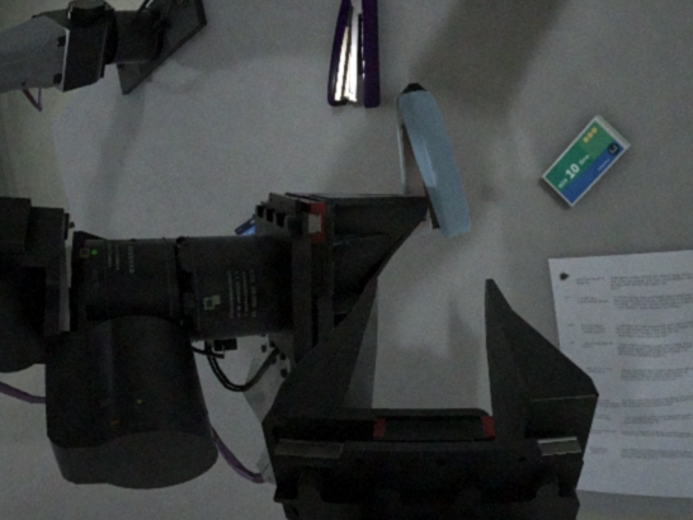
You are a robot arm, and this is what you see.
The purple stapler at 350,71 appears at a camera distance of 14 in.
The green blue staple box at 567,171 appears at a camera distance of 11 in.
The light blue stapler at 416,146 appears at a camera distance of 11 in.
